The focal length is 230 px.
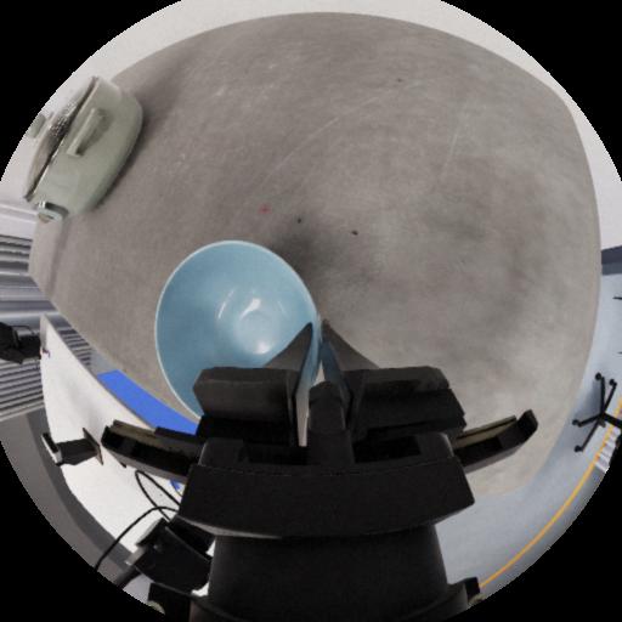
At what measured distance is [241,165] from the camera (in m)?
0.210

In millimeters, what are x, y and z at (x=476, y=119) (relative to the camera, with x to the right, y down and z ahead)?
(206, -238, 164)

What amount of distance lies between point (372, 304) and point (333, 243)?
63mm

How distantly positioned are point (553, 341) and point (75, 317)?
0.718 m

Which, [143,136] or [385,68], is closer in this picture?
[385,68]

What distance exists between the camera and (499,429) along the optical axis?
0.198 ft

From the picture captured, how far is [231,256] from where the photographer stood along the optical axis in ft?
0.471

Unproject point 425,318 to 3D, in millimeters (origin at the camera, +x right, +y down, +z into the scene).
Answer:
(101, 7, 187)

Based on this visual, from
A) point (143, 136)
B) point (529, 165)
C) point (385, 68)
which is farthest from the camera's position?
point (143, 136)

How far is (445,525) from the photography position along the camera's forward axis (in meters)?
0.869

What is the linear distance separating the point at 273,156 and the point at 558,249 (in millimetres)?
347

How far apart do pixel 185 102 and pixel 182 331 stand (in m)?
0.368

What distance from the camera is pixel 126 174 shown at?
24.1cm

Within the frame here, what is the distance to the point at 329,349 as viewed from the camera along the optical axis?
0.333ft

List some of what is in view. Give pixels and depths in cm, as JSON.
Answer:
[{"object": "grey-green pot", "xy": [99, 163], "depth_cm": 18.4}]

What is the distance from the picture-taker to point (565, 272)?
0.154 metres

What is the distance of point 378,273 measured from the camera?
19.2 cm
